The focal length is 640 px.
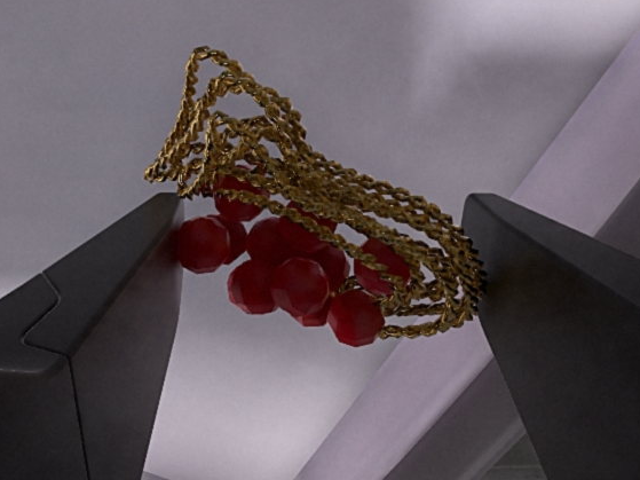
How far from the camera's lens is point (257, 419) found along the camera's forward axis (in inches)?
7.23

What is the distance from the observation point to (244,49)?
0.128 m

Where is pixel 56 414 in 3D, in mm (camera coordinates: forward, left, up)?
(54, 23, -15)

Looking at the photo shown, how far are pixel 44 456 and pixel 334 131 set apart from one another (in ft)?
0.331

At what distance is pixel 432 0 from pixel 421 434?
9.8 cm

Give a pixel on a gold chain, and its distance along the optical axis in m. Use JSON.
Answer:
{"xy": [277, 250], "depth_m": 0.099}

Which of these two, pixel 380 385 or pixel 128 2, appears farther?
pixel 380 385

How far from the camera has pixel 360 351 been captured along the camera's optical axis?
6.82 inches

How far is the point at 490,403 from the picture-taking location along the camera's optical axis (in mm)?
145

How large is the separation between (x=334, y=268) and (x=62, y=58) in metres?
0.074

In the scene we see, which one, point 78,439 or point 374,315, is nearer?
point 78,439

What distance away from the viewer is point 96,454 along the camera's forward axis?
65 millimetres

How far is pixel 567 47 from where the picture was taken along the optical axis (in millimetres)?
135

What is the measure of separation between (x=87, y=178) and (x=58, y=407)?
9.6 cm

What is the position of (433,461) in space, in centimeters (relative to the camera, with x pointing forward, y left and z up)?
(15.4, -2.4, -4.9)

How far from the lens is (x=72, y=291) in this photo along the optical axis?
0.218ft

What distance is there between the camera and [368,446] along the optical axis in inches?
6.82
